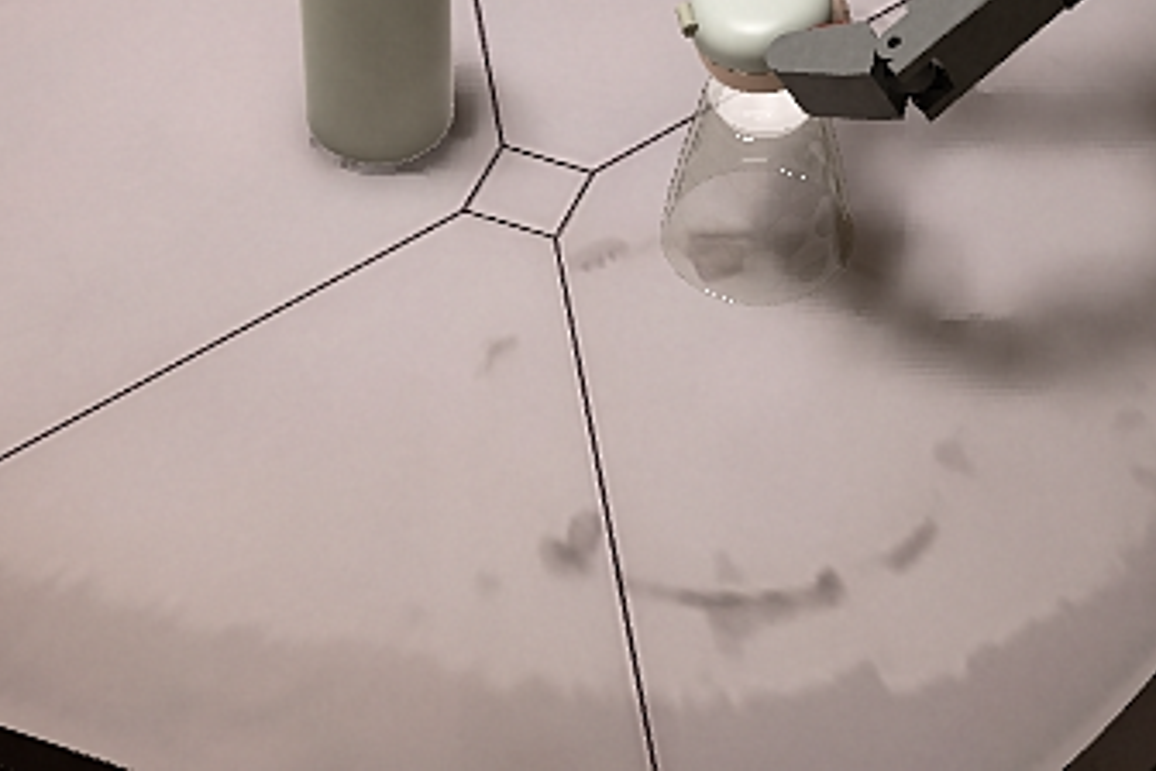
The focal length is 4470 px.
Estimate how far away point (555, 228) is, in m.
1.944
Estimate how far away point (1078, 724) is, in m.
1.759
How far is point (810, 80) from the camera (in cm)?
180.6
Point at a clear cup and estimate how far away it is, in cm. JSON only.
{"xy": [768, 211], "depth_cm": 188.5}
